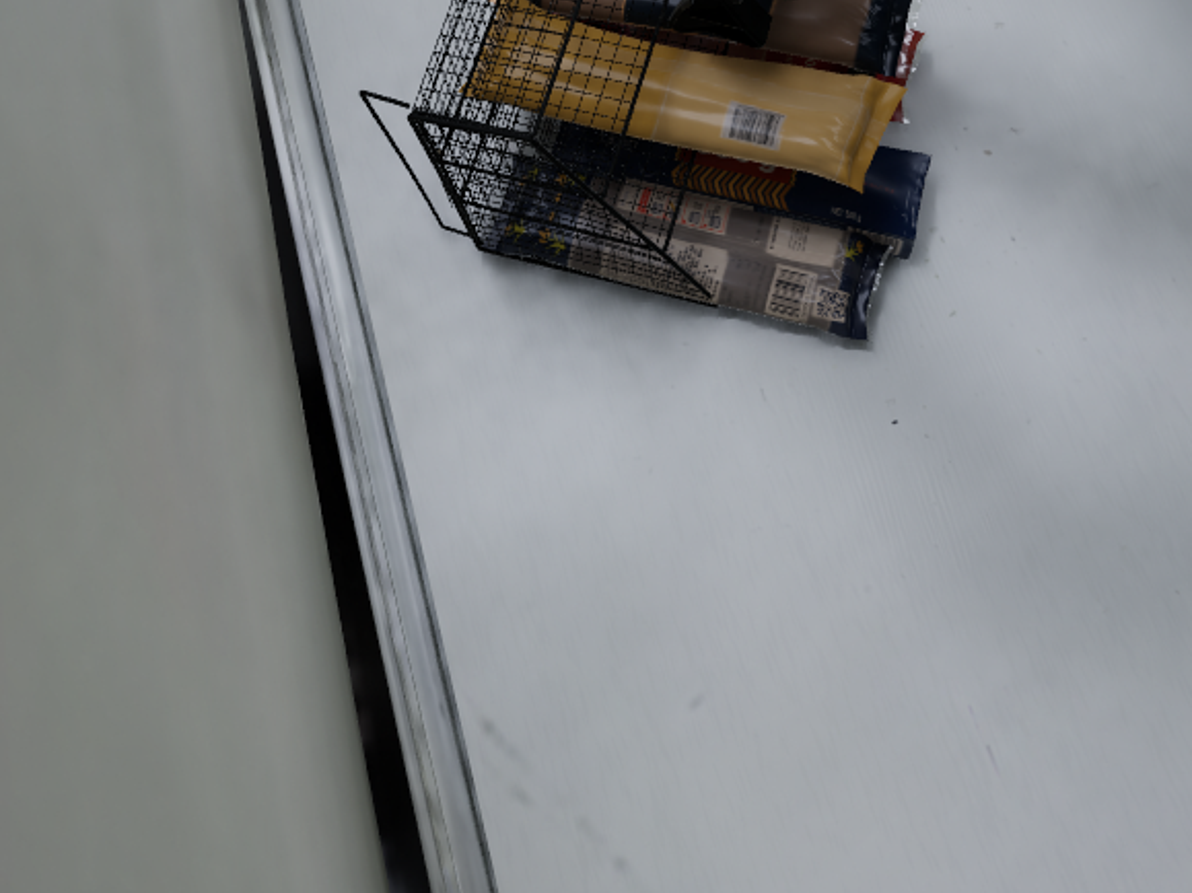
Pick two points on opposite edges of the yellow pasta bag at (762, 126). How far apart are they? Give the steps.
Actual span ≈ 7.1 cm
Endpoints: (754, 160), (778, 63)
Apparent span = √((778 - 754)² + (160 - 63)²) = 100 px
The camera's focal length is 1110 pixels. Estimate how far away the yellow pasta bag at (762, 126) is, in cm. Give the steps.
Distance from the camera = focal length × actual span / apparent span = 1110 × 7.1 / 100 = 78.8 cm
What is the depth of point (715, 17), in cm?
74.7
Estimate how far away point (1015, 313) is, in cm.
80.4
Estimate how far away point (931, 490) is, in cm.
77.8
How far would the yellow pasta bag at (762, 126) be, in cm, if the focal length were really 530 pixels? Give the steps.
Distance from the camera = focal length × actual span / apparent span = 530 × 7.1 / 100 = 37.6 cm
